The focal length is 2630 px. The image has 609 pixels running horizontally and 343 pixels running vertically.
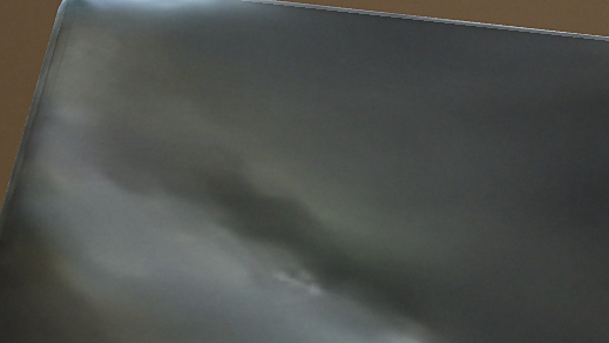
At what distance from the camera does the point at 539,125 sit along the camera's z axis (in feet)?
3.797

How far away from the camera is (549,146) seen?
1144mm

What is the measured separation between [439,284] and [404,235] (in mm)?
35

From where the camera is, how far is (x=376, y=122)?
3.788 feet

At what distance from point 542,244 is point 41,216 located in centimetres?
20.7

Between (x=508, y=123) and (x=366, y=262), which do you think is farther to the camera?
(x=508, y=123)

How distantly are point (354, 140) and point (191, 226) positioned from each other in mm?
95

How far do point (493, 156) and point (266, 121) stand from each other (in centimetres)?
10.1

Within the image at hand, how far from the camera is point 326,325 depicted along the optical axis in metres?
1.036

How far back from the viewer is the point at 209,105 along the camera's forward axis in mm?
1162

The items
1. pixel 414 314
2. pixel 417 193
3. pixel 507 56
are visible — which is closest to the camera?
pixel 414 314

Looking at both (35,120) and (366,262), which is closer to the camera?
(366,262)

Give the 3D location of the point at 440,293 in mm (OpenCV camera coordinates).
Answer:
(55, 49, 1056)

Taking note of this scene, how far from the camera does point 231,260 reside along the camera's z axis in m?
1.069

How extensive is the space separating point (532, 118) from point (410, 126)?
55mm

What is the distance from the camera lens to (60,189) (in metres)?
1.106

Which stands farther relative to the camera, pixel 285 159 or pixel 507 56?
pixel 507 56

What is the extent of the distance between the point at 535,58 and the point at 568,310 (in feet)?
0.611

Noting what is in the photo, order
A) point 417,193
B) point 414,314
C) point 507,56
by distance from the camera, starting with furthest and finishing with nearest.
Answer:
1. point 507,56
2. point 417,193
3. point 414,314

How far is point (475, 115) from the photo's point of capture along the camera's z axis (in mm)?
1162

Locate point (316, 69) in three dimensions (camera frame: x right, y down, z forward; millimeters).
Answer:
(5, -46, 1188)

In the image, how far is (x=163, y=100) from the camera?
1.163m

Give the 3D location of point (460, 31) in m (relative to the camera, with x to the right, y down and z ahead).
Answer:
(0.072, -0.065, 1.219)
